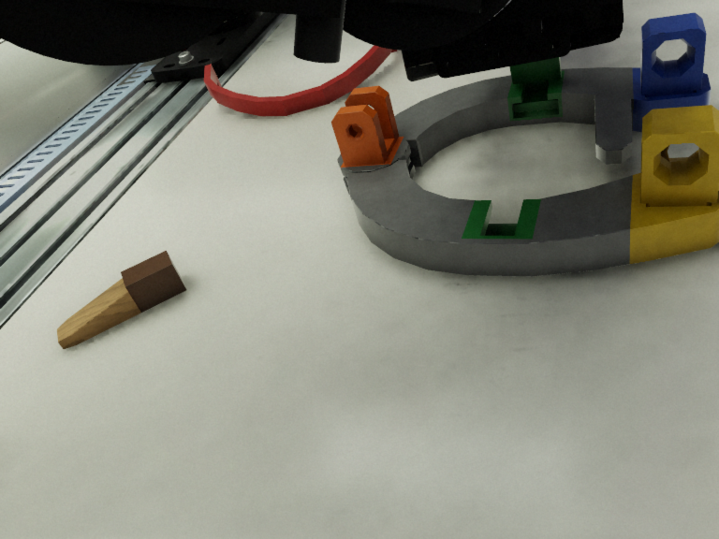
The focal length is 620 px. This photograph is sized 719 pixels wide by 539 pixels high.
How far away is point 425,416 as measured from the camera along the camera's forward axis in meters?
0.193

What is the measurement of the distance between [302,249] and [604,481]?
0.164 metres

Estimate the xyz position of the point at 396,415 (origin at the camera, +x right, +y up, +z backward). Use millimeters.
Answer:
(12, -47, -196)

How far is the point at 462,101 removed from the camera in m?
0.321

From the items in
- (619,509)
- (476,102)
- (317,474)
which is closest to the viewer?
(619,509)

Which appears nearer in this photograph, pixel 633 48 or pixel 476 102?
pixel 476 102

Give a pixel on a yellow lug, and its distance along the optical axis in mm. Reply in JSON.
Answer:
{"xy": [681, 174], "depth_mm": 212}

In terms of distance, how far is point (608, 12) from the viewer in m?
0.215

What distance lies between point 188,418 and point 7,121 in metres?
0.455

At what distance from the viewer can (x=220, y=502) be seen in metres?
0.188

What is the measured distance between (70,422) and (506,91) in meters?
0.252

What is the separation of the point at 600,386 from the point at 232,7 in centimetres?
14.9

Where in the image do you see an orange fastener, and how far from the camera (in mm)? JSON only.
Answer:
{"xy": [364, 139], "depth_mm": 285}

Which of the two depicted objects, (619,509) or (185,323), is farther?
(185,323)

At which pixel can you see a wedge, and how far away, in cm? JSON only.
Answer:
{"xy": [137, 282], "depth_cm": 26.7}

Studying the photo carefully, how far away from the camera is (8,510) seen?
0.679 ft

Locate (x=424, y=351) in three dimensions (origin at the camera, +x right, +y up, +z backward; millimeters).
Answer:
(23, -29, -214)

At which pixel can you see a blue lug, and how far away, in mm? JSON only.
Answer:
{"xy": [686, 79], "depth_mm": 268}

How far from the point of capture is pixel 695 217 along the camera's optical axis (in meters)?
0.209

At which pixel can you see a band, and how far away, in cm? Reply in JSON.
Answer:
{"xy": [272, 104], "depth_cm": 40.3}

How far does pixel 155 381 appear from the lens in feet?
0.781

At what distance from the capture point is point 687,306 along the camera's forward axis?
200 mm
